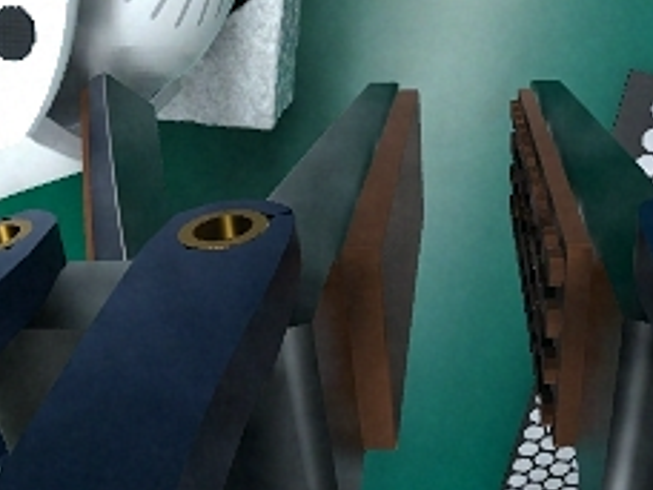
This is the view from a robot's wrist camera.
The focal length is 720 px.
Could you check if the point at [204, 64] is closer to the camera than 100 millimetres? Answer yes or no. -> no
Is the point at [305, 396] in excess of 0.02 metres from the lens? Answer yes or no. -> yes
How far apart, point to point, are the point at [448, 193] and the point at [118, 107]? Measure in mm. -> 158
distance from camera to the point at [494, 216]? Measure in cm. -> 27.7
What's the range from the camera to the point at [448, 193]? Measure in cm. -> 27.5
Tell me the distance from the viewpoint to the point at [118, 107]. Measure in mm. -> 146
